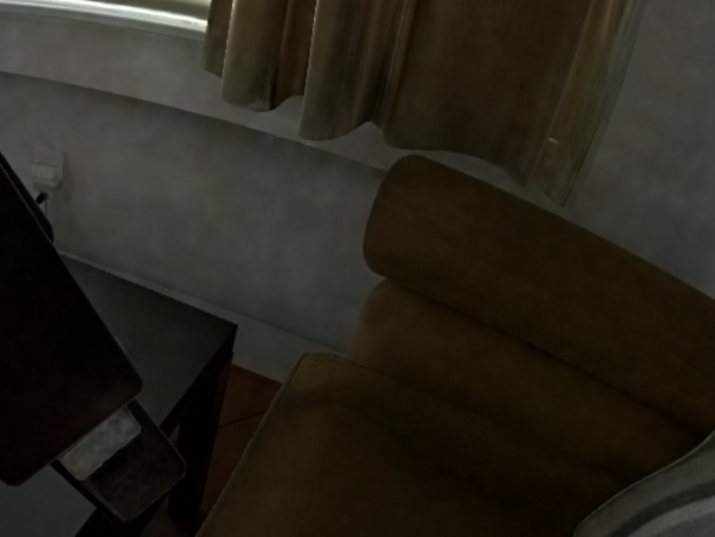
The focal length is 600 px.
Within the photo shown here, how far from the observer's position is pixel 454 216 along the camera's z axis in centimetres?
78.9

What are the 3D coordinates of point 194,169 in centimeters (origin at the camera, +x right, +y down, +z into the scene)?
(-33.4, -21.2, 121.8)

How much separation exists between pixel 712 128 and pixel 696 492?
67.1 cm

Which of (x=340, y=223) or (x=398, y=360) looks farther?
(x=340, y=223)

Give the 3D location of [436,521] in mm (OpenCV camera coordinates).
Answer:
(101, 288, 657)

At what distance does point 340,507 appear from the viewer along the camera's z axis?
636 millimetres

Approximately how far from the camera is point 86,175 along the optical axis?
1.273 meters

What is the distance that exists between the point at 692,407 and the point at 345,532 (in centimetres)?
52.3

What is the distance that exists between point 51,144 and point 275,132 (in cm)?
58.2

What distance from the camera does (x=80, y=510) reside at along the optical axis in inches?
20.41

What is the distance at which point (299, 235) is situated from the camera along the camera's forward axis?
1.249m

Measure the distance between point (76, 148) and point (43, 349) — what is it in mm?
1344

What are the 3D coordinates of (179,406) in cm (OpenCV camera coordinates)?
(-21.7, 16.7, 69.6)

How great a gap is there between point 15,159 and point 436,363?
110.7 cm

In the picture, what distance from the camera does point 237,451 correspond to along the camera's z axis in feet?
3.982

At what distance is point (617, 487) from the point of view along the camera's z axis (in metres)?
0.817

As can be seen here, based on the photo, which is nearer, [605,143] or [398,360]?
[398,360]

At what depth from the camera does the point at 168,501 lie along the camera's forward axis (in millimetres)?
1050

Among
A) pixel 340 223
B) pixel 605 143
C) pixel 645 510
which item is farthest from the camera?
pixel 340 223

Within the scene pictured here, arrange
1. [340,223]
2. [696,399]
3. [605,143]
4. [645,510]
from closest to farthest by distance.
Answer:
[645,510]
[696,399]
[605,143]
[340,223]

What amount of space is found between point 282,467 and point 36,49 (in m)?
0.971

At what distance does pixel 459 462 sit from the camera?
0.757 meters

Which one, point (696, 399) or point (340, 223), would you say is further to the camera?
point (340, 223)
